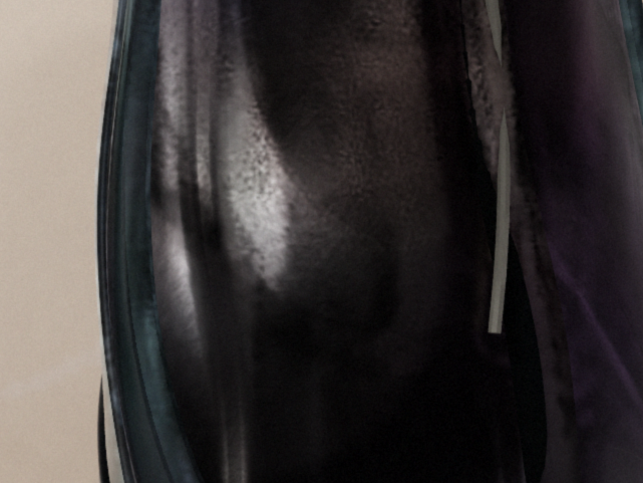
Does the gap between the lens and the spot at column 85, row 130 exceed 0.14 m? yep
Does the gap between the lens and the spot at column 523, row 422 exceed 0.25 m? nope
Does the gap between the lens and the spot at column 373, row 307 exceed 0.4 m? nope
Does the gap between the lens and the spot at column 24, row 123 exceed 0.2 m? yep
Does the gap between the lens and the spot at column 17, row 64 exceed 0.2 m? yep
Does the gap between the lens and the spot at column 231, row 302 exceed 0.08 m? yep
